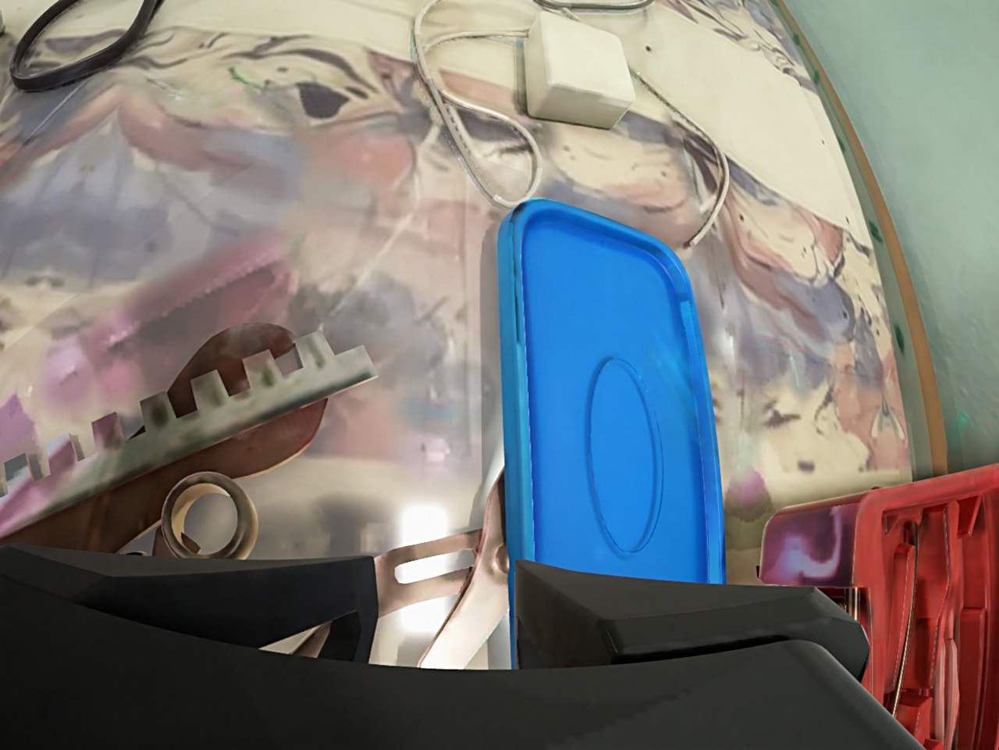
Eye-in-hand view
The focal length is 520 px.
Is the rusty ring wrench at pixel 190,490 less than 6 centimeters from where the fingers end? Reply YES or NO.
NO.

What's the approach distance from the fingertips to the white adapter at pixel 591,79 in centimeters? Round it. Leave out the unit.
14

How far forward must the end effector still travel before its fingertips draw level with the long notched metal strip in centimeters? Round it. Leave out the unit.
4

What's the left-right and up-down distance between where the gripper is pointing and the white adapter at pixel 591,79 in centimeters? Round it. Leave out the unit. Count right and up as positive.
[6, 18]

